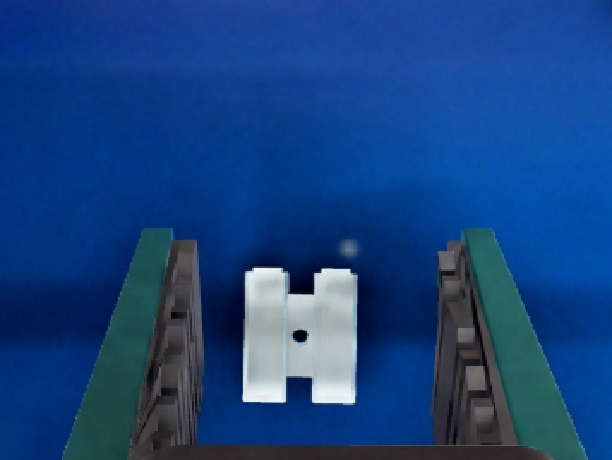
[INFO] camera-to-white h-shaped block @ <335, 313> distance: 15.2 centimeters
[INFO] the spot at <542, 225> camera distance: 16.0 centimeters
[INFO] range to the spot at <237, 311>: 15.9 centimeters
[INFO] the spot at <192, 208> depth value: 16.0 centimeters
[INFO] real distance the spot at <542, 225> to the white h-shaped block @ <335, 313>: 3.8 centimeters
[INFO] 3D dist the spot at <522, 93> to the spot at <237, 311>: 5.9 centimeters
